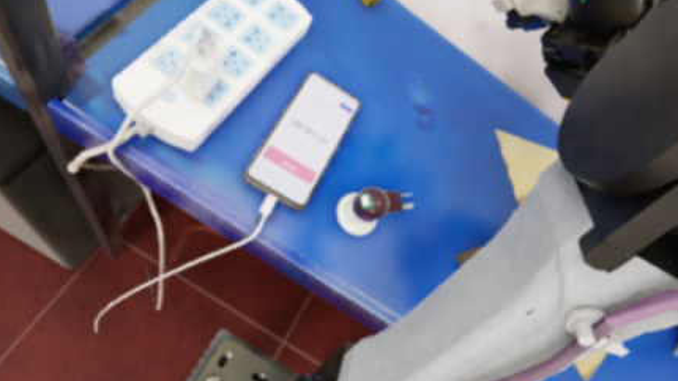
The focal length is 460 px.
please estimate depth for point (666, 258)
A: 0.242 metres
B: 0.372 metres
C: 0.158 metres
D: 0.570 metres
C
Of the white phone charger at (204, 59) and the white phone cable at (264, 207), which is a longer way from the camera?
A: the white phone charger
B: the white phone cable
B
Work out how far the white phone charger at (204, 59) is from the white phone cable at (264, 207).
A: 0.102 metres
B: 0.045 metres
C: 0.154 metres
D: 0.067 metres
C
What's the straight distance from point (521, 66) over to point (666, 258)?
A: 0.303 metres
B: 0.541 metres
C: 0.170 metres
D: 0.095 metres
B
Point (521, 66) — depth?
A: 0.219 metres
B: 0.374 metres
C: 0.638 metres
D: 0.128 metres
C
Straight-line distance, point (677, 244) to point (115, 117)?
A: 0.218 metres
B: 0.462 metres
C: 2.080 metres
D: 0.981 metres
B
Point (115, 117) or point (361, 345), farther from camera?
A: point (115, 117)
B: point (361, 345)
A
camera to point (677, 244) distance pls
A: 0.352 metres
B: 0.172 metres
B
